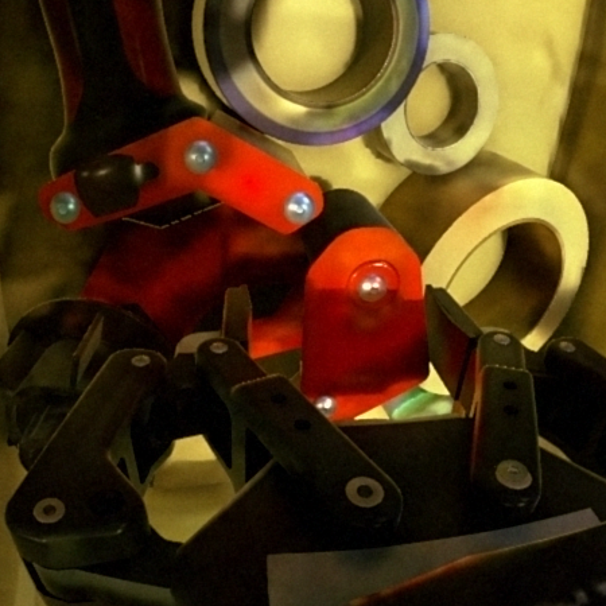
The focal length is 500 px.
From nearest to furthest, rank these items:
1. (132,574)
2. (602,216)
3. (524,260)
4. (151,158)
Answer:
(132,574) → (151,158) → (602,216) → (524,260)

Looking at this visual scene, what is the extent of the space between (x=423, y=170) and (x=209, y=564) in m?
0.174

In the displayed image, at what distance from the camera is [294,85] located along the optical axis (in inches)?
7.09

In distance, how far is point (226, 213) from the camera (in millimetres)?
183

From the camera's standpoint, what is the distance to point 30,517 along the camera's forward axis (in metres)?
0.065

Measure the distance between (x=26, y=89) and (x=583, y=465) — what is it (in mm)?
209

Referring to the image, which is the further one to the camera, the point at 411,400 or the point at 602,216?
the point at 411,400

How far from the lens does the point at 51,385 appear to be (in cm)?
15.7

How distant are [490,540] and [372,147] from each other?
0.173 metres

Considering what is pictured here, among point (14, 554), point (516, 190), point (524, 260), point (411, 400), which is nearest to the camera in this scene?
point (14, 554)

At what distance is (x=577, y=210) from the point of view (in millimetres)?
210

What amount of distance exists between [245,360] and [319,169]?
11.6 centimetres

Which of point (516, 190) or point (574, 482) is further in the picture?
point (516, 190)

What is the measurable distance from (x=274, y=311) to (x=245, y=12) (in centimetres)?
11.5

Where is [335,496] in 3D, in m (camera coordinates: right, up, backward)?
(0.005, -0.029, -0.071)

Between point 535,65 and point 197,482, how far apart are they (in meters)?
0.296

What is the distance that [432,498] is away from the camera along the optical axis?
78mm

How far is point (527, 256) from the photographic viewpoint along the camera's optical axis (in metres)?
0.252

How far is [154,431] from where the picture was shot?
4.42 inches

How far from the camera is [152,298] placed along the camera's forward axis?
0.194 m

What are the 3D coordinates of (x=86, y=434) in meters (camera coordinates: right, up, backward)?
(-0.040, -0.025, -0.085)

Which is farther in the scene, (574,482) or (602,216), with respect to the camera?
(602,216)

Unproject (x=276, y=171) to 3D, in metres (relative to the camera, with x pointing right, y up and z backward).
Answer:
(-0.007, 0.033, -0.124)
